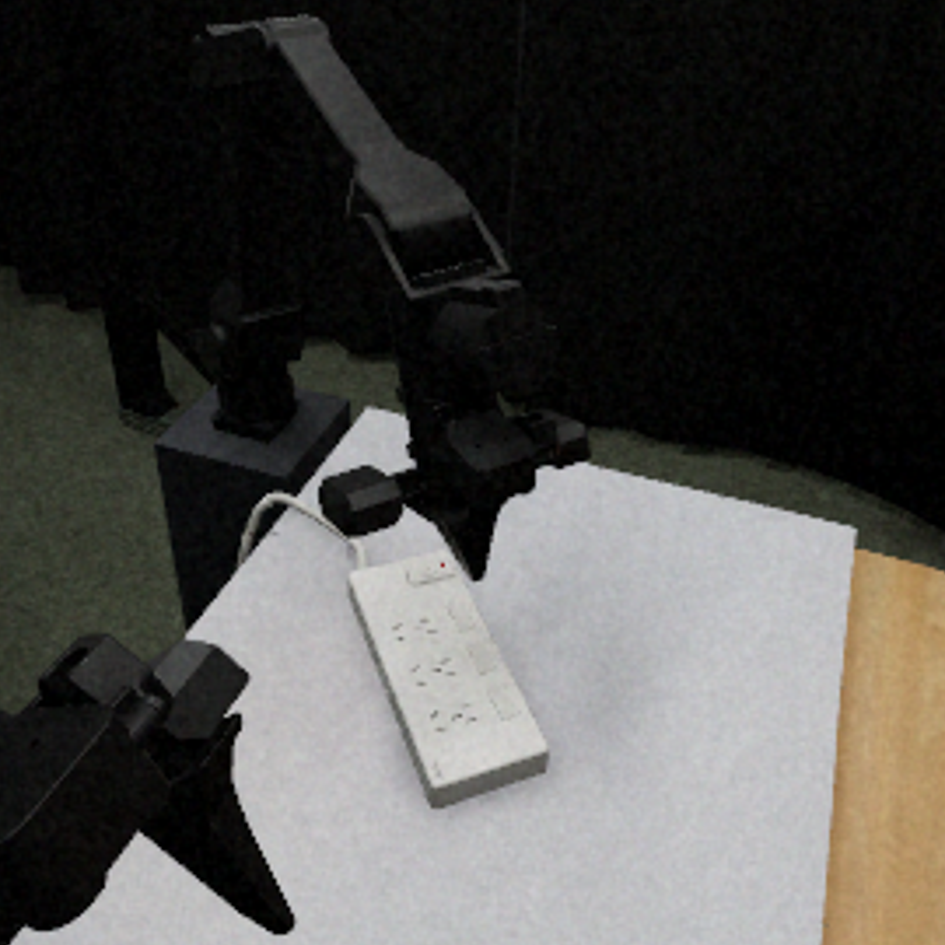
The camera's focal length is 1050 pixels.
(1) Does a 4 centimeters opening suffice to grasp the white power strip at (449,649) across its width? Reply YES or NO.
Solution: NO
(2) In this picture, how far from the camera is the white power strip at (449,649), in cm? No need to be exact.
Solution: 80
